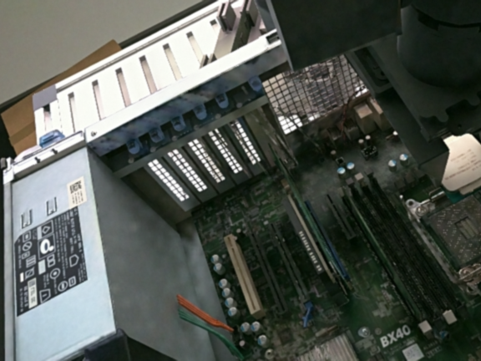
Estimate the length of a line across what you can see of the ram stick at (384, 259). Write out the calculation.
Physical span: about 13.7 cm
Edge pixels: (340, 186), (422, 321)
Span in the image = sqrt((422 - 340)^2 + (321 - 186)^2) = 158 px
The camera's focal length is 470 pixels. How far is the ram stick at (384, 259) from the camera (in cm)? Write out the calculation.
Depth = focal length * physical span / span in the image = 470 * 13.7 / 158 = 40.8 cm
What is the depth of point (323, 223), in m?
0.448
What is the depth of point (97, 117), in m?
0.660
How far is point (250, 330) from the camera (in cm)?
40.1
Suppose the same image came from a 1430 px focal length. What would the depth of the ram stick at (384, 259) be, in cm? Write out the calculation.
Depth = focal length * physical span / span in the image = 1430 * 13.7 / 158 = 124.0 cm
